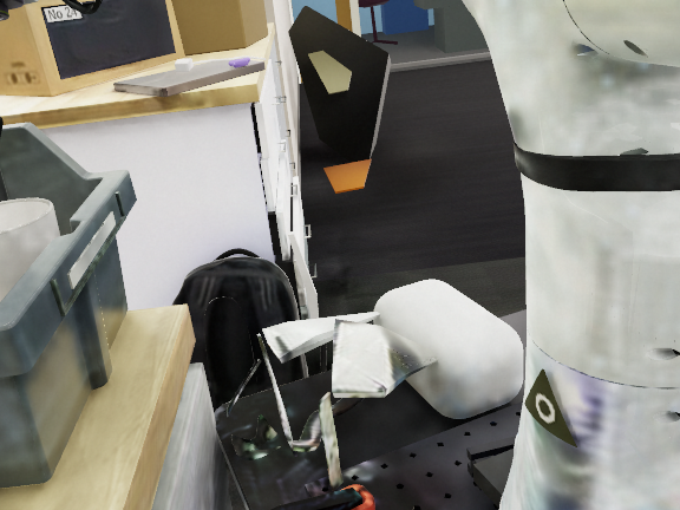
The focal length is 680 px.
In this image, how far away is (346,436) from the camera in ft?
1.94

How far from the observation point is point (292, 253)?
6.234ft

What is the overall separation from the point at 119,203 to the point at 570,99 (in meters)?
0.35

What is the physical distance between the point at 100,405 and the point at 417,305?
11.53 inches

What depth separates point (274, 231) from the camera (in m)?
1.81

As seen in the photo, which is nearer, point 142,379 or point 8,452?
point 8,452

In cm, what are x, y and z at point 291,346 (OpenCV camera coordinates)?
(-4.2, 7.8, 57.5)

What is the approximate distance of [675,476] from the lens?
1.082ft

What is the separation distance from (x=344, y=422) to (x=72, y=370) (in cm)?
25.5

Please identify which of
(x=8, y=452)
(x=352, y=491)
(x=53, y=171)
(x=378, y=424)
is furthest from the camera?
(x=378, y=424)

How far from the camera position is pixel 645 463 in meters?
0.33

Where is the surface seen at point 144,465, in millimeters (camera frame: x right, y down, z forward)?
(-124, 134, 424)

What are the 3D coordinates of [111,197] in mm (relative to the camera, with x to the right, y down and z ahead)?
(-176, -44, 513)

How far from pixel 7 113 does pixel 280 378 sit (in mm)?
937

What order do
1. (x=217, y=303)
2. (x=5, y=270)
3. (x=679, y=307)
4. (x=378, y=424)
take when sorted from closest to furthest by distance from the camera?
(x=679, y=307)
(x=5, y=270)
(x=378, y=424)
(x=217, y=303)

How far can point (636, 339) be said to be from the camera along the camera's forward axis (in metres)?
0.31

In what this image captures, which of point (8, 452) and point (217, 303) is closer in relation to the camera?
point (8, 452)

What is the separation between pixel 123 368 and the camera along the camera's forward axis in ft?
1.68

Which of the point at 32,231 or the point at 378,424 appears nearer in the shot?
the point at 32,231

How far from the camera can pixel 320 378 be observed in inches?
26.68

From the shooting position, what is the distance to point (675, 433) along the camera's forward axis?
0.32 metres

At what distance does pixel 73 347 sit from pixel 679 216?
0.37 metres

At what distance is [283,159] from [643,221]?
1967 mm
